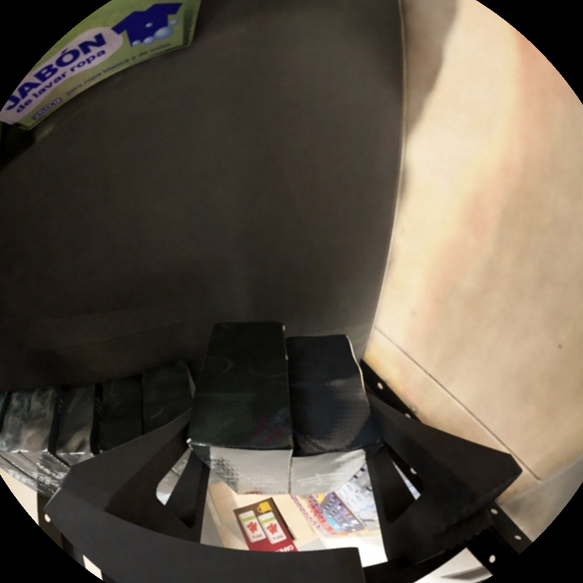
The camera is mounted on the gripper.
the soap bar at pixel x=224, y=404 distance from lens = 0.08 m
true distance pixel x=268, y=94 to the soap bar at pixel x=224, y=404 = 0.15 m
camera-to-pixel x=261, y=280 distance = 0.16 m
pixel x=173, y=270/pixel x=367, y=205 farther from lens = pixel x=367, y=205
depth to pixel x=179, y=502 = 0.06 m
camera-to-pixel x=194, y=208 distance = 0.12 m
